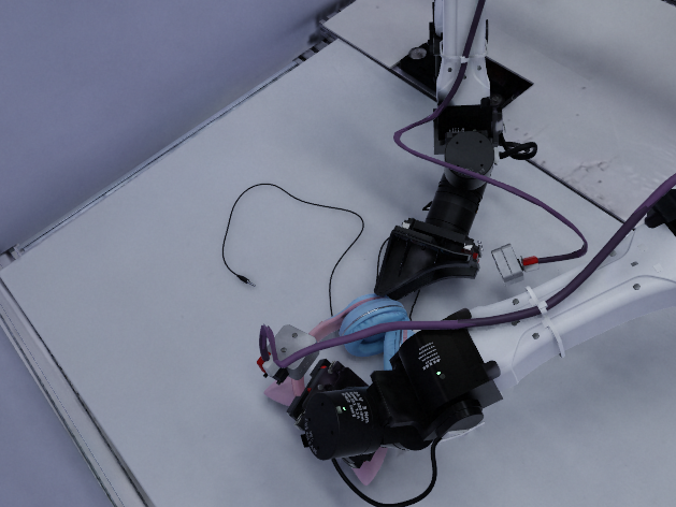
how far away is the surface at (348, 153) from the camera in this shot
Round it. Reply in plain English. The depth of the surface at (348, 153) is 1.04 m.
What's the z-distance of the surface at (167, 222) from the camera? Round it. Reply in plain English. The distance from the camera to the surface at (167, 222) is 1.01 m.
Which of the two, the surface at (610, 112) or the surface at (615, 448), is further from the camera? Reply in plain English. Of the surface at (610, 112) and the surface at (615, 448), the one farther from the camera is the surface at (610, 112).
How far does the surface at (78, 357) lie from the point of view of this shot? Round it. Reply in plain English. Seen from the camera, the surface at (78, 357) lies at a depth of 0.90 m.
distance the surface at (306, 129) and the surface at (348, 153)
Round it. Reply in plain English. The distance separating the surface at (306, 129) and the surface at (348, 153) is roughly 0.09 m.
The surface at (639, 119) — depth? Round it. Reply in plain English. From where the picture was taken, the surface at (639, 119) is about 1.00 m away.
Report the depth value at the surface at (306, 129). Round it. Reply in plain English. Relative to the camera, the surface at (306, 129) sits at a depth of 1.08 m.
